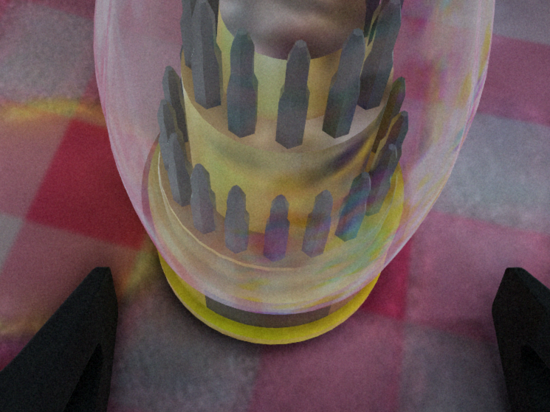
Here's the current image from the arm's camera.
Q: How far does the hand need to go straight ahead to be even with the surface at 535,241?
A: 0.7 inches
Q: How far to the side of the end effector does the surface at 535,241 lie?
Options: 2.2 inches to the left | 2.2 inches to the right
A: 2.2 inches to the right
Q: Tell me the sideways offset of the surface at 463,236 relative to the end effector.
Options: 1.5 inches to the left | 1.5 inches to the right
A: 1.5 inches to the right
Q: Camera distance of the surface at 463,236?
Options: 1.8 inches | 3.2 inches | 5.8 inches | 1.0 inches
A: 5.8 inches
